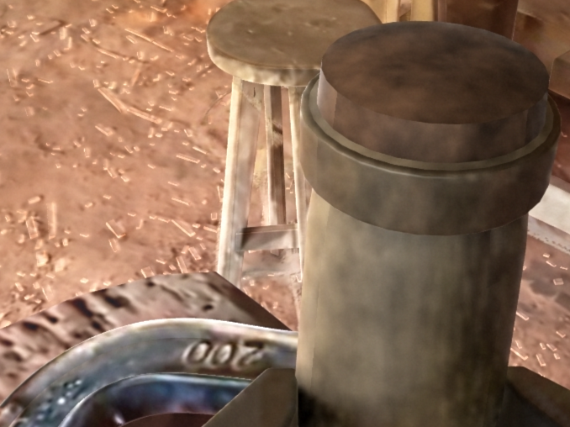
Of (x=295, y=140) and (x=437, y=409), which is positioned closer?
(x=437, y=409)

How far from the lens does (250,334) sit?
35.8cm

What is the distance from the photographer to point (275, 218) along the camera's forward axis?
1425mm

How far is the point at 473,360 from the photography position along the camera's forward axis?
0.287ft

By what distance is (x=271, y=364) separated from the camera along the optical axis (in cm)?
34.8

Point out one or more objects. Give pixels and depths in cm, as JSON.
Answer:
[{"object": "wood handled chisel", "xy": [425, 181], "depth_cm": 7.2}]

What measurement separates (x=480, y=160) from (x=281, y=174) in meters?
1.299

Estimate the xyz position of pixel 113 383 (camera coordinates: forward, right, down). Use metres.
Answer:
(0.349, -0.072, 0.072)

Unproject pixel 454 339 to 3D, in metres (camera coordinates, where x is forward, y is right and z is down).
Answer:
(0.085, 0.018, 0.013)

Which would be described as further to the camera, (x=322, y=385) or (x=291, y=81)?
(x=291, y=81)

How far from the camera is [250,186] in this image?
3.987 feet

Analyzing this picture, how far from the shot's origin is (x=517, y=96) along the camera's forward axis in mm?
74

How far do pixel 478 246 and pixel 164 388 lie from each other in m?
0.287

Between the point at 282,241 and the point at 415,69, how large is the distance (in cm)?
112.3

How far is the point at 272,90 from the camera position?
1231 millimetres

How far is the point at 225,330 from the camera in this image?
36.3 cm

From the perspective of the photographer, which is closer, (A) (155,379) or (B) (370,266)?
(B) (370,266)

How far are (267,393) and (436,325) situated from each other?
0.024 meters
